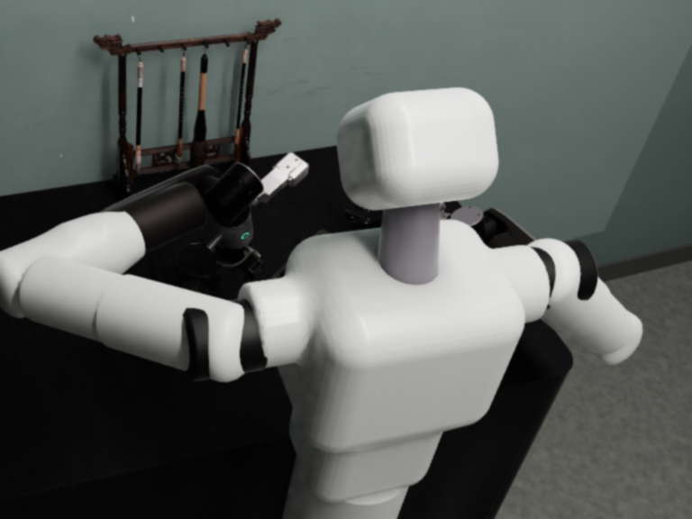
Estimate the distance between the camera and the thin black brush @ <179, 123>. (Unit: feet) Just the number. 5.9
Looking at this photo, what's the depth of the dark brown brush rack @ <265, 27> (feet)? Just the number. 5.8
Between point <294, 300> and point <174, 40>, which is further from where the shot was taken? point <174, 40>
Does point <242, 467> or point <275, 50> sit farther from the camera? point <275, 50>
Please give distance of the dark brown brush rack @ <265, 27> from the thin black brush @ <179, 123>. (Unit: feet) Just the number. 0.8
